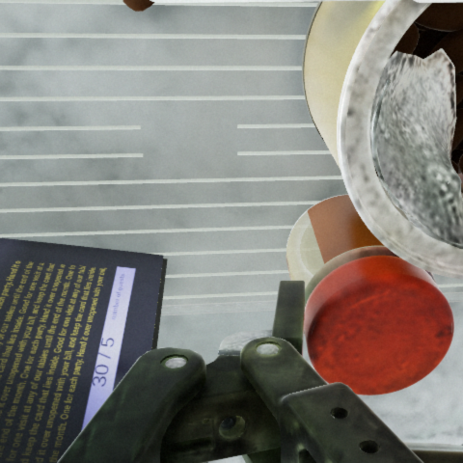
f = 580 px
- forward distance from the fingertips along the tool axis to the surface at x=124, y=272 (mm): 29
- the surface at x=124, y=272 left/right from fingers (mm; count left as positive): 94
